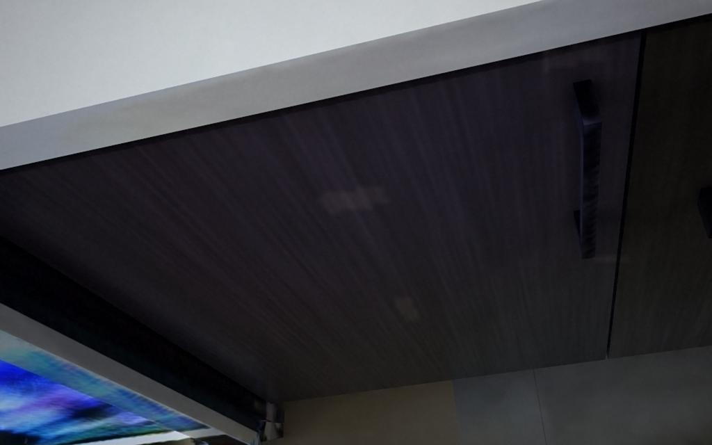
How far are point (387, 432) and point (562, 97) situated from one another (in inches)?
32.06

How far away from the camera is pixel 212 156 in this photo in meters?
0.54

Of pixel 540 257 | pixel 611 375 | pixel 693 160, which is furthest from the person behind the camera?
pixel 611 375

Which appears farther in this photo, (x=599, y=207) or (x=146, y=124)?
(x=599, y=207)

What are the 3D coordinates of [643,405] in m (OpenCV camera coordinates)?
(0.434, 0.276, 1.102)

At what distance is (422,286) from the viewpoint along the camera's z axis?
2.544 feet

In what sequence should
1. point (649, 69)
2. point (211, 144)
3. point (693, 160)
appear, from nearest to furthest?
point (649, 69) < point (211, 144) < point (693, 160)

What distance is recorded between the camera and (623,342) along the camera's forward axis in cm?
99.2

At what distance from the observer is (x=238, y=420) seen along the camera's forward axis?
3.554ft

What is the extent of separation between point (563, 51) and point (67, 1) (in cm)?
34.0

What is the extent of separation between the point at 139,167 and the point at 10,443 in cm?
68.8

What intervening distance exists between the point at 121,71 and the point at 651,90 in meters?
0.35

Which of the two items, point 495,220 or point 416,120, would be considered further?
point 495,220

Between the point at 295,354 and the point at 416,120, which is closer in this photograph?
the point at 416,120

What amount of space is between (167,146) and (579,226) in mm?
355

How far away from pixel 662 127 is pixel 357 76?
24.3 cm

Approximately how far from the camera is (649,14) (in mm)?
416

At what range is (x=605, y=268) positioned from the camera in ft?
2.51

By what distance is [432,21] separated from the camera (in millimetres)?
414

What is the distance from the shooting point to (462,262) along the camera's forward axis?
0.73 metres

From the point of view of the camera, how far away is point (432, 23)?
41.4 cm

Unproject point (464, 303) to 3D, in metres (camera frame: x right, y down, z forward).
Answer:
(0.123, 0.092, 0.828)

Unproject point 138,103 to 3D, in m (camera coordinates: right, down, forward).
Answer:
(-0.137, -0.075, 0.459)
